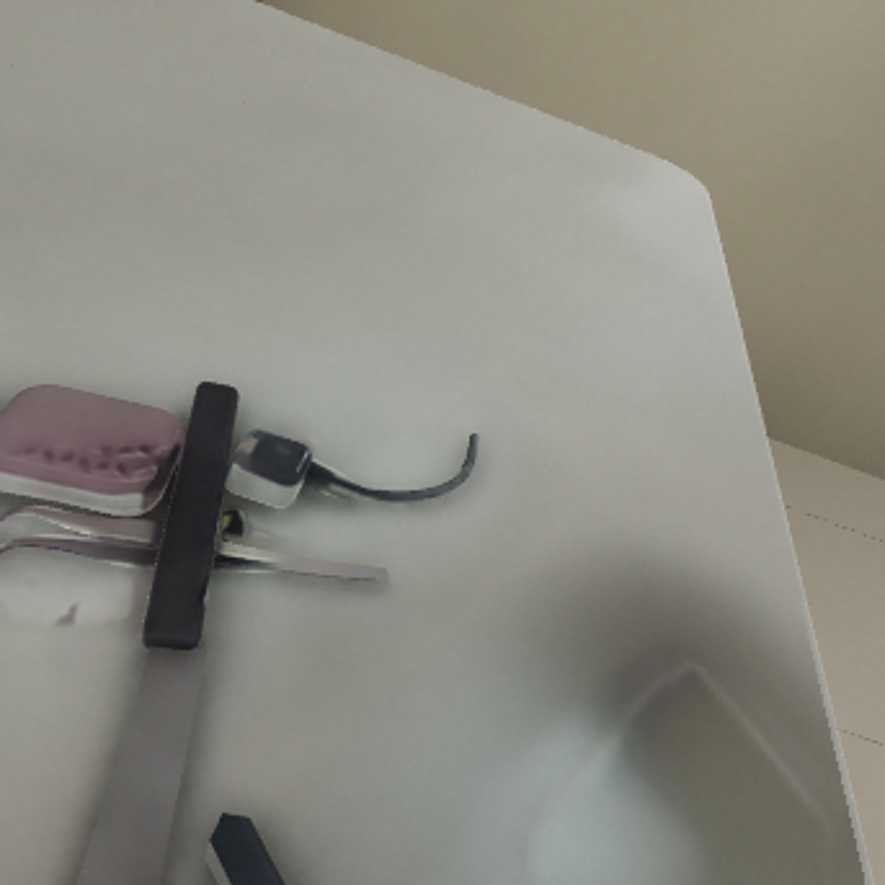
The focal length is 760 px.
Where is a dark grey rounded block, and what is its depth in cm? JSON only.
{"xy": [277, 478], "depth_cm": 24.7}
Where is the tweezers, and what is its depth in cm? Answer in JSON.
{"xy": [76, 522], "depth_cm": 21.9}
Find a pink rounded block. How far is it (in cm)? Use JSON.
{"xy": [117, 442], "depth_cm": 24.4}
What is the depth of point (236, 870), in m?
0.16
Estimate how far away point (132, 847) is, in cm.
16.6
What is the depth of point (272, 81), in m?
0.55
